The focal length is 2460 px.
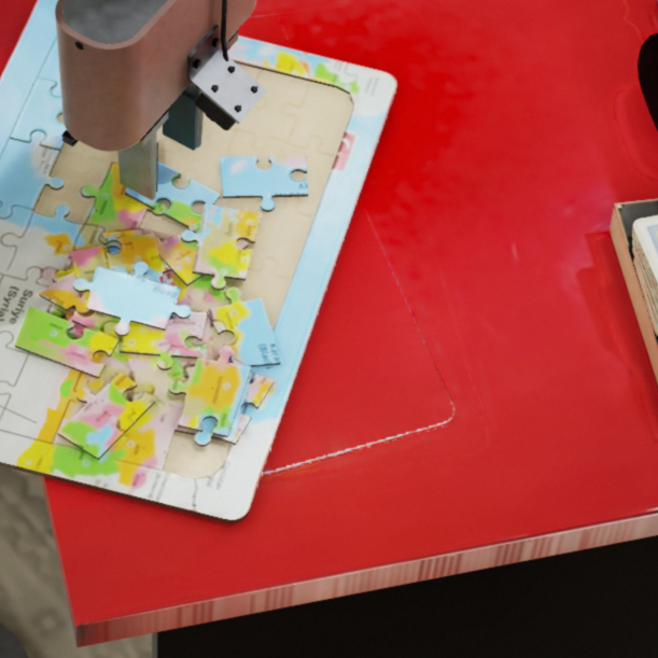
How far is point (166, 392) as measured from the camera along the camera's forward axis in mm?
1315

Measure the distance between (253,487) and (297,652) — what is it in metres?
0.161

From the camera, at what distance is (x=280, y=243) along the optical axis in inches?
54.37

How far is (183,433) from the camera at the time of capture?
1303 millimetres

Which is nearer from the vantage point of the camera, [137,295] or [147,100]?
[147,100]

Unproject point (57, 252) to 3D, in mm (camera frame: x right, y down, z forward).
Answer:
(-151, -42, 1366)

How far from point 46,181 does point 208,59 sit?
0.501ft

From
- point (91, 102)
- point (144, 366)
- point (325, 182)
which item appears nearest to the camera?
point (91, 102)

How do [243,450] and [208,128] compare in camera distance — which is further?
[208,128]

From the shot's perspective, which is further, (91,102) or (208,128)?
(208,128)

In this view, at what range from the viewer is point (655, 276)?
132.8cm

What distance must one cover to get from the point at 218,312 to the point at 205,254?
1.53 inches

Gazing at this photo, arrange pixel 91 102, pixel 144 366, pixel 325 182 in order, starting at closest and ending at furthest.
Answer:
pixel 91 102, pixel 144 366, pixel 325 182

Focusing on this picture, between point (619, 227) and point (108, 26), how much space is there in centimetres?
33.1

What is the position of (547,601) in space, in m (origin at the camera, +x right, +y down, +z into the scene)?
(0.126, 0.157, 1.419)

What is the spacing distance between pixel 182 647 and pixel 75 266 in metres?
0.221

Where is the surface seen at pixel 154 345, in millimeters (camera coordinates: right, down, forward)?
(-94, 9, 1330)

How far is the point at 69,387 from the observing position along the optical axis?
131.3 cm

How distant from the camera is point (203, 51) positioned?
128.0 centimetres

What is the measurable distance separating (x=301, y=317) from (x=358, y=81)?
0.581 feet

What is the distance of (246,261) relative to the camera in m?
1.365

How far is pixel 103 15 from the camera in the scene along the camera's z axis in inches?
47.74

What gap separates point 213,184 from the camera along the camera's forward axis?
1.403 meters
